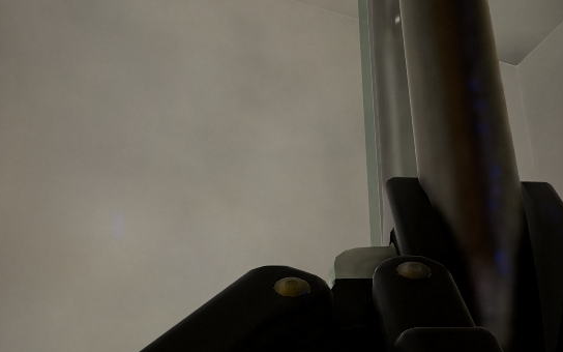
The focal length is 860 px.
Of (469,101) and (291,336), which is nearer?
(291,336)

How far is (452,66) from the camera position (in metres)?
0.17

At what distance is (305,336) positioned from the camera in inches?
4.62

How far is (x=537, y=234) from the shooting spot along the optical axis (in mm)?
154

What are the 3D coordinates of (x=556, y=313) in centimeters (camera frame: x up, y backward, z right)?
(-2.3, -14.2, 4.5)

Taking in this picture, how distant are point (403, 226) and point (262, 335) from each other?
0.147 feet

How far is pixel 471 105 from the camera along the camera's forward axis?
0.533ft

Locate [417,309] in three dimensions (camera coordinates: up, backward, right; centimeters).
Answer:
(-1.8, -11.7, 1.8)

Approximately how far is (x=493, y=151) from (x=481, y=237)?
0.02 metres

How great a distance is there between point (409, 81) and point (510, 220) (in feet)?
0.13

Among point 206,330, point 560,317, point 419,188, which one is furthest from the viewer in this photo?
point 419,188

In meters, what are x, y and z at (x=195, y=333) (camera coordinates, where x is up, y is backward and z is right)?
(-0.020, -0.111, -0.011)

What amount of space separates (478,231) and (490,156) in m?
0.02

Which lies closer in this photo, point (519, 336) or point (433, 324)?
point (433, 324)

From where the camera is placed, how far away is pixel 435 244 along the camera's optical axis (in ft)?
0.46

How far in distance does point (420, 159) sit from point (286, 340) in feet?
0.20

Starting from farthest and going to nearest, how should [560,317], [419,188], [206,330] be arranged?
[419,188], [560,317], [206,330]

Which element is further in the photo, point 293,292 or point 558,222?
point 558,222

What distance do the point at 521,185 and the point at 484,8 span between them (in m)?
0.04

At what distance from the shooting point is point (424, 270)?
127 mm

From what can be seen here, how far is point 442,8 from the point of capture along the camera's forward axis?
0.18 m

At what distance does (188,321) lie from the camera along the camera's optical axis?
113 mm

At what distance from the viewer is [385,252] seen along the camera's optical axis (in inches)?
5.69
